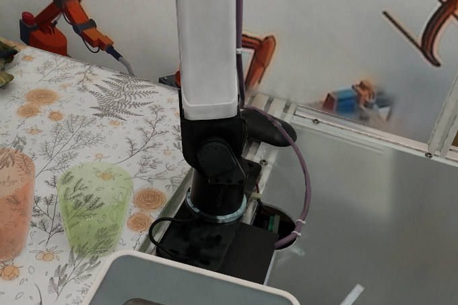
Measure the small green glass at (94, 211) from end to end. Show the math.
Real size: about 10.0 cm
Endpoints: (94, 161), (94, 257)
Size in the image = 257 - 161 = 96 px
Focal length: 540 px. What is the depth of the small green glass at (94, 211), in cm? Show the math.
Distance from the camera = focal length * real size / size in the image = 540 * 10.0 / 96 = 56.2 cm
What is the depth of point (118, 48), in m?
0.953
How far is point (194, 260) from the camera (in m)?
0.564
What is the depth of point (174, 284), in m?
0.476
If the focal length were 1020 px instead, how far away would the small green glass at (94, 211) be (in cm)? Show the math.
Distance from the camera = focal length * real size / size in the image = 1020 * 10.0 / 96 = 106.2 cm
